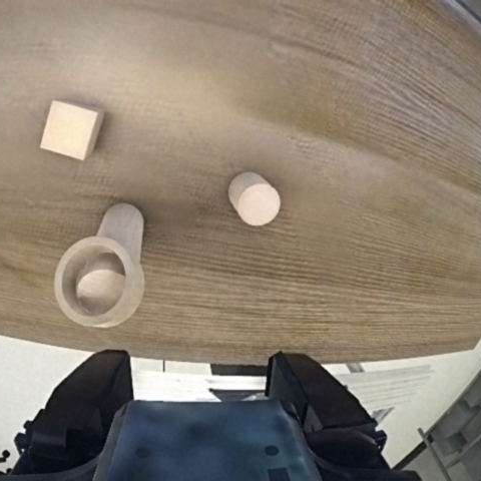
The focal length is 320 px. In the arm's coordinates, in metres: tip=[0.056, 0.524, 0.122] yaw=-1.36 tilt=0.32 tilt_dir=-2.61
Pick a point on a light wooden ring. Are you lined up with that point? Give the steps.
Light wooden ring: pixel (132, 268)
Spot straight below the gripper: (178, 226)
Offset right in the image ≈ -0.024 m
Offset up in the image ≈ 0.025 m (measured parallel to the ground, though from here the point appears below the landing spot)
Image right, in the arm's axes = (cos(yaw), sin(yaw)) = (cos(-1.36), sin(-1.36)) = (0.209, -0.978)
Image up, in the arm's axes = (-sin(yaw), cos(yaw)) = (0.978, 0.209)
Move = offset right × image right + offset up × image up = -0.024 × (0.209, -0.978) + 0.025 × (0.978, 0.209) = (0.019, 0.029) m
Goal = tip + move = (0.056, 0.524) + (0.019, 0.029) = (0.075, 0.553) m
Distance to move = √(0.019² + 0.029²) = 0.035 m
Lined up (within 0.02 m)? 0.035 ≥ 0.02, so no
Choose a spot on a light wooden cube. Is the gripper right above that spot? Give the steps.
Light wooden cube: pixel (78, 126)
Spot straight below the gripper: (178, 226)
Offset right in the image ≈ -0.058 m
Offset up in the image ≈ 0.079 m
Image right, in the arm's axes = (cos(yaw), sin(yaw)) = (cos(-1.36), sin(-1.36)) = (0.209, -0.978)
Image up, in the arm's axes = (-sin(yaw), cos(yaw)) = (0.978, 0.209)
Move = offset right × image right + offset up × image up = -0.058 × (0.209, -0.978) + 0.079 × (0.978, 0.209) = (0.065, 0.073) m
Goal = tip + move = (0.056, 0.524) + (0.065, 0.073) = (0.121, 0.597) m
Distance to move = √(0.065² + 0.073²) = 0.098 m
Lined up (within 0.02 m)? 0.098 ≥ 0.02, so no
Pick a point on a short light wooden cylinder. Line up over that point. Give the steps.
Short light wooden cylinder: pixel (260, 196)
Spot straight below the gripper: (178, 226)
Offset right in the image ≈ 0.051 m
Offset up in the image ≈ 0.032 m
Image right, in the arm's axes = (cos(yaw), sin(yaw)) = (cos(-1.36), sin(-1.36)) = (0.209, -0.978)
Image up, in the arm's axes = (-sin(yaw), cos(yaw)) = (0.978, 0.209)
Move = offset right × image right + offset up × image up = 0.051 × (0.209, -0.978) + 0.032 × (0.978, 0.209) = (0.042, -0.043) m
Goal = tip + move = (0.056, 0.524) + (0.042, -0.043) = (0.098, 0.481) m
Distance to move = √(0.042² + (-0.043)²) = 0.060 m
Lined up before the move (within 0.02 m)? 0.060 ≥ 0.02, so no
